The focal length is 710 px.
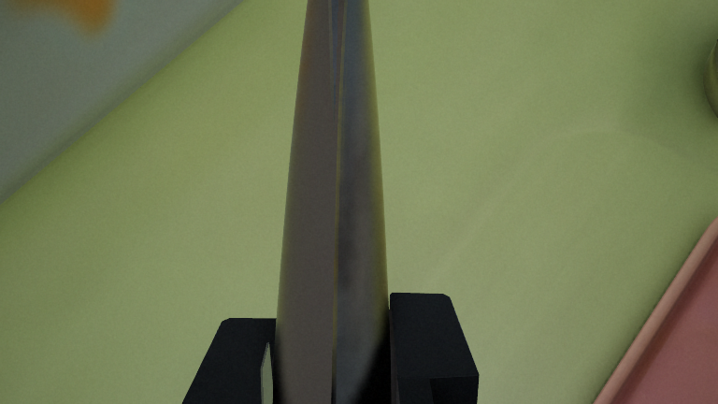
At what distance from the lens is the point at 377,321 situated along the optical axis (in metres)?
0.077

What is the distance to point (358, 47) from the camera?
0.341 feet

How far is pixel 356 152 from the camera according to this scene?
0.296ft

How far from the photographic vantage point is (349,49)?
4.01 inches

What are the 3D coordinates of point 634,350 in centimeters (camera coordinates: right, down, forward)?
(9.9, 5.3, 25.5)

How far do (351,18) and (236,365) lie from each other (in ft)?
0.183

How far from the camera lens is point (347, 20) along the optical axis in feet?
0.347

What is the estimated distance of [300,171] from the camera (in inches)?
3.52

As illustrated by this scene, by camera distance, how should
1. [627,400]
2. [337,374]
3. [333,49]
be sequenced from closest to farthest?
[337,374] < [333,49] < [627,400]

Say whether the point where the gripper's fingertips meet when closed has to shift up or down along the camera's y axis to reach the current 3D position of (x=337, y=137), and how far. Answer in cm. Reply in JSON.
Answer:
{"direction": "up", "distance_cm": 2.7}

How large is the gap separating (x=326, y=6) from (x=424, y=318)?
0.053m

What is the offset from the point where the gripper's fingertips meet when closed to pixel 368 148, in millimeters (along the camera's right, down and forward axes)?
(4, -26, 2)

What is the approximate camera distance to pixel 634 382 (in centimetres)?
25.8

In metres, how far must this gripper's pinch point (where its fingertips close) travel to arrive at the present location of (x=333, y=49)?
0.042

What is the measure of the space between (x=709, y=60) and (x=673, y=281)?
118 mm

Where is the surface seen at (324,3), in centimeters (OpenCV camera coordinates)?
(-0.5, -3.1, 10.9)

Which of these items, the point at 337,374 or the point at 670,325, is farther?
the point at 670,325

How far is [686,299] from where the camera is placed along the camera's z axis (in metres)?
0.274

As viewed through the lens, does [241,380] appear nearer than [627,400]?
Yes

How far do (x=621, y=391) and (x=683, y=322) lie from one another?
0.134ft

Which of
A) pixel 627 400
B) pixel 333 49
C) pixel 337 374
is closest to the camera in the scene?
pixel 337 374

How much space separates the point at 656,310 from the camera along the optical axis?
0.861ft

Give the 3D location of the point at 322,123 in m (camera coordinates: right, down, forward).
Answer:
(-0.005, -0.010, 0.092)

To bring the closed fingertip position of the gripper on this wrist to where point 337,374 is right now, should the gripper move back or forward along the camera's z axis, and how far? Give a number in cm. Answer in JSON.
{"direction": "back", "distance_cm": 2.1}

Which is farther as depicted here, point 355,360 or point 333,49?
point 333,49

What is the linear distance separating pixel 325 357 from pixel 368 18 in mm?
62

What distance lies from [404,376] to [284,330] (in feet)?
0.048
